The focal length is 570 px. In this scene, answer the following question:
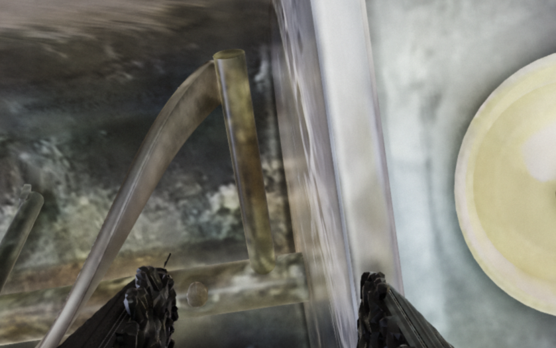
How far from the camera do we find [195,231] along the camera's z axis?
564mm

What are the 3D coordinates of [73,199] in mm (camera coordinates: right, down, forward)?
(-196, 24, 547)

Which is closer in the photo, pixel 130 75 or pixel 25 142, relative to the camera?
pixel 130 75

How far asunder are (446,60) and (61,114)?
1.252ft

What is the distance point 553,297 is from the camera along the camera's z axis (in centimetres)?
18.5

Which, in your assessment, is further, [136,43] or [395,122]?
[136,43]

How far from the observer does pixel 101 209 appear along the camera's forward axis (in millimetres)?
553

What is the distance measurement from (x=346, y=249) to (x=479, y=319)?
0.087 m

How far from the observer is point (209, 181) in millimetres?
550

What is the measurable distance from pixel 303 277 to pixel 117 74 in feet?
0.719

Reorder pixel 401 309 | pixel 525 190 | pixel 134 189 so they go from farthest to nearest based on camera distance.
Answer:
pixel 134 189
pixel 525 190
pixel 401 309

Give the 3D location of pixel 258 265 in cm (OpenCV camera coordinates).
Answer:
(-1.3, 5.9, 37.0)

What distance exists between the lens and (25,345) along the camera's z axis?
0.555 meters

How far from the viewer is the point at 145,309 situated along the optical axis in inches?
3.07

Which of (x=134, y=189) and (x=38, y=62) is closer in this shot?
(x=134, y=189)

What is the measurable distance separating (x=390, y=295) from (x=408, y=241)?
0.111m

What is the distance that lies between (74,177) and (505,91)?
0.445m

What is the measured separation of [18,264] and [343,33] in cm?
52.5

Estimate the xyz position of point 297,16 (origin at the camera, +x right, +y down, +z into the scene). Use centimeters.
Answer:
(0.6, -4.7, 17.0)

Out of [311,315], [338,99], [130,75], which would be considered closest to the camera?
[338,99]

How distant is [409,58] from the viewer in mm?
190

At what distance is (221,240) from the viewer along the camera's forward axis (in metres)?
0.566

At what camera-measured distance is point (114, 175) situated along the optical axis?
0.539 meters
